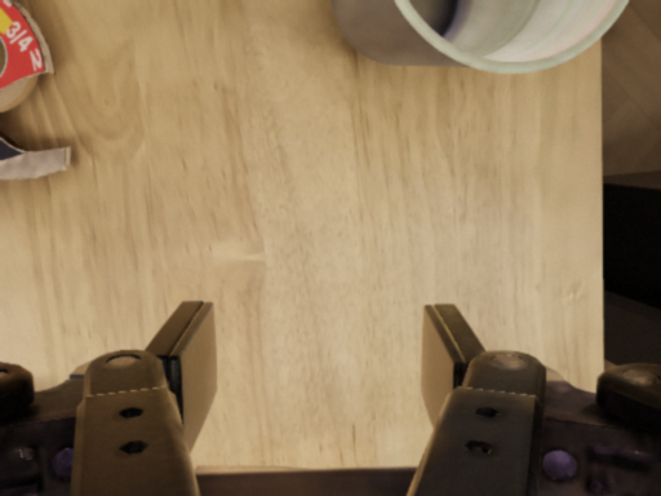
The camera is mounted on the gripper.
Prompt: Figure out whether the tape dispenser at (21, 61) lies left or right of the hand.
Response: left

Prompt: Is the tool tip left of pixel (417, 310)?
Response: yes

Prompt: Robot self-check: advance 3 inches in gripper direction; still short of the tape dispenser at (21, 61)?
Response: yes

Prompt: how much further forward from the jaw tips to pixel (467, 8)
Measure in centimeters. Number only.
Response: 19.5

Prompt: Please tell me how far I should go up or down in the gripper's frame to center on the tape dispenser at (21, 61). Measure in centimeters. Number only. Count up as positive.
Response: +7.1

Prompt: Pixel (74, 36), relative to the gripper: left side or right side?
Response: left

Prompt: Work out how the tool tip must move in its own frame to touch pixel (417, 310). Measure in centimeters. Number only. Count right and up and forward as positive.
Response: (+4.9, -5.5, +21.0)

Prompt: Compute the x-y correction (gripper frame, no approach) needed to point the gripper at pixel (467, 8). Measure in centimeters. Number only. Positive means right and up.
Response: (+6.7, +9.7)

